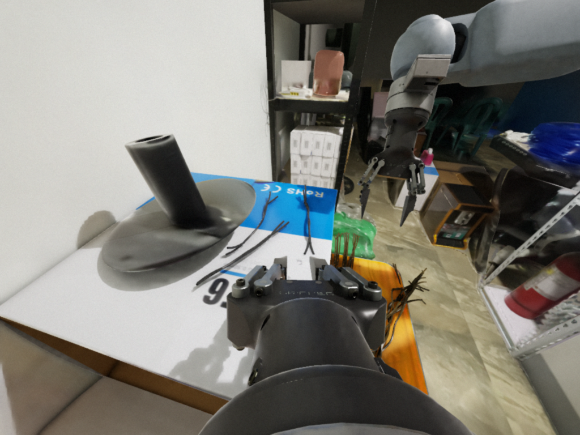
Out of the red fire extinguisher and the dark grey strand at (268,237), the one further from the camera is the red fire extinguisher.
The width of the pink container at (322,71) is 12.9 centimeters.
